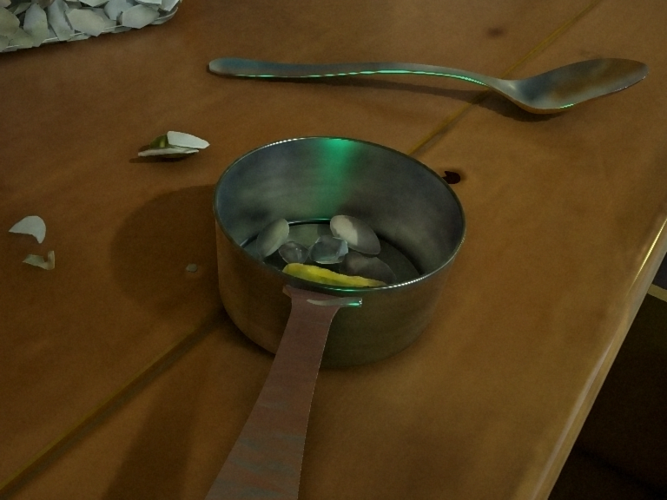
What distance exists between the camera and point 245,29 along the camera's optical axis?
311mm

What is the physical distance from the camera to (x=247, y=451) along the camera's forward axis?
120mm

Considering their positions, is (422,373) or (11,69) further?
(11,69)

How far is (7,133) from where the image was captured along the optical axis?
0.750ft

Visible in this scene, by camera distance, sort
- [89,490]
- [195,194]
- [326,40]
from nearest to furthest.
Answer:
1. [89,490]
2. [195,194]
3. [326,40]

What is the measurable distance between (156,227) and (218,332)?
0.147 feet

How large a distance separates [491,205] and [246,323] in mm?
100

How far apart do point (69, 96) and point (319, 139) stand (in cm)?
11.1

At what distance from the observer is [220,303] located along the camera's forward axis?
17.9 cm

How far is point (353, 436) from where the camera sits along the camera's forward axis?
15.3cm

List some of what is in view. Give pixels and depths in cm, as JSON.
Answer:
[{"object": "small white fragment", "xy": [36, 225], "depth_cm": 19.2}, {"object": "metal spoon", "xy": [551, 85], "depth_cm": 28.6}, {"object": "seed", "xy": [359, 239], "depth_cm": 19.6}]

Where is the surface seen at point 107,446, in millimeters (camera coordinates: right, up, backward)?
(-47, -41, -144)

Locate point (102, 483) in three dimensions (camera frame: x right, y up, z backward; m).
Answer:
(-0.046, -0.046, -0.138)

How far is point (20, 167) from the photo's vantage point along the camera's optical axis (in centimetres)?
21.5

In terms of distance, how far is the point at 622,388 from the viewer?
420 millimetres

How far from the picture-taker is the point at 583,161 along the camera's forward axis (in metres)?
0.255

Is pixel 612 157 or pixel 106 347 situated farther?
pixel 612 157

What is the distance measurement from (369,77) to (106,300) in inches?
6.21
